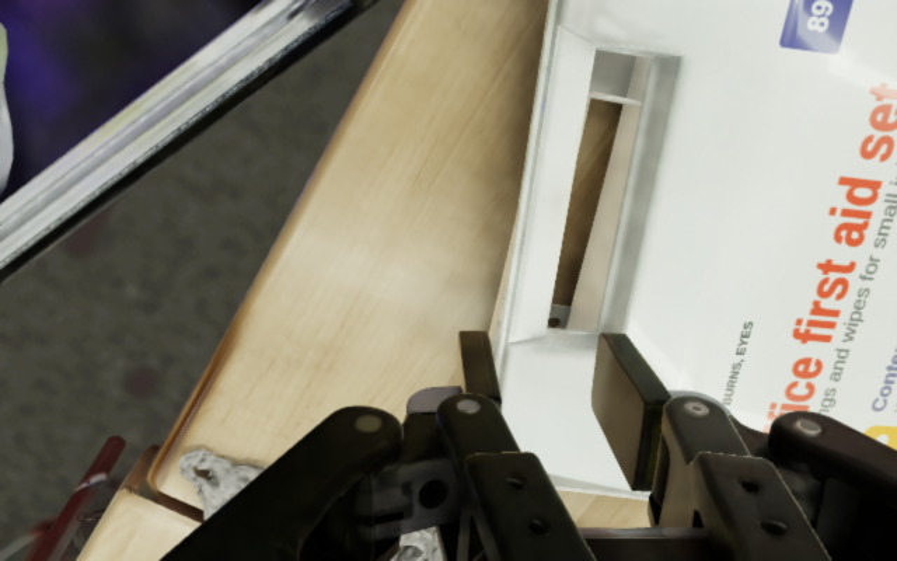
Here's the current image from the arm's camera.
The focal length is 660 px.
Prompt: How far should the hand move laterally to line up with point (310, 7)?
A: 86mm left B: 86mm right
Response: A

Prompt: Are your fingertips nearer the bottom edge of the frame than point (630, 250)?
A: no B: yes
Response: B

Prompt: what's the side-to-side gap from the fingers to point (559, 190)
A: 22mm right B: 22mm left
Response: A

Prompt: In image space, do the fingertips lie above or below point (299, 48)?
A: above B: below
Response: B

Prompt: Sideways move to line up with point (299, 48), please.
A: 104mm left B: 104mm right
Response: A

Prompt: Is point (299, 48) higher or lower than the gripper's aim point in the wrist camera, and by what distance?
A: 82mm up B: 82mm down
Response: A

